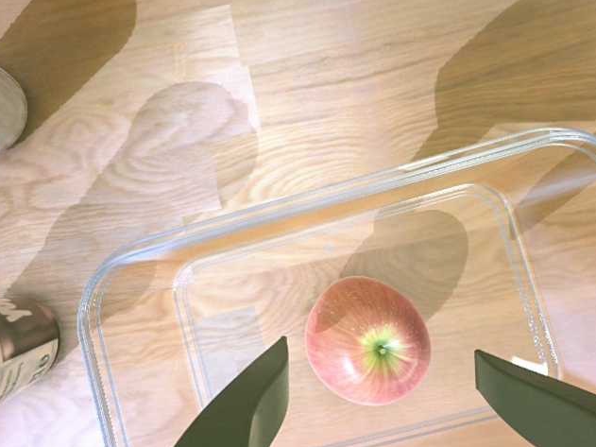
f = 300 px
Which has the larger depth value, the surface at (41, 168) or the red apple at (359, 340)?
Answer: It's the surface at (41, 168).
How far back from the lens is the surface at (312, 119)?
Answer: 8.6 inches or so.
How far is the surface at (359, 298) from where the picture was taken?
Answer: 6.2 inches.
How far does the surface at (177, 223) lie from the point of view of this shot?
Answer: The camera is 8.6 inches from the surface at (177, 223).
